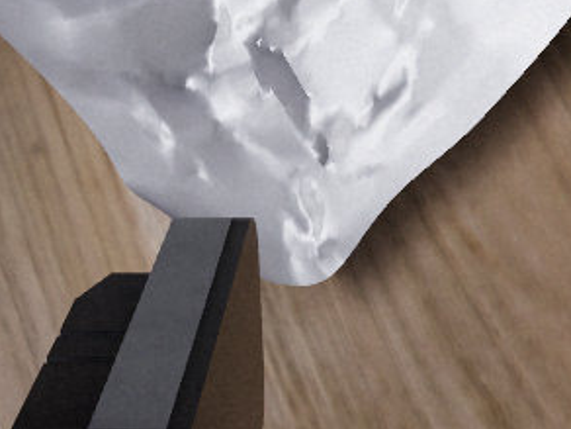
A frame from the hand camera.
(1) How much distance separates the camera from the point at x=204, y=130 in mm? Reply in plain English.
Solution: 319 mm, roughly.
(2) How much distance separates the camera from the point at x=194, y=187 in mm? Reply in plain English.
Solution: 321 mm, roughly.
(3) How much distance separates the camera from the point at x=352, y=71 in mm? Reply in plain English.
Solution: 309 mm, roughly.
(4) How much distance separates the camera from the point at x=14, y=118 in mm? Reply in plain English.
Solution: 394 mm, roughly.
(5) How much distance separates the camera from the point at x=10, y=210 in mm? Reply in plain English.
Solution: 400 mm, roughly.
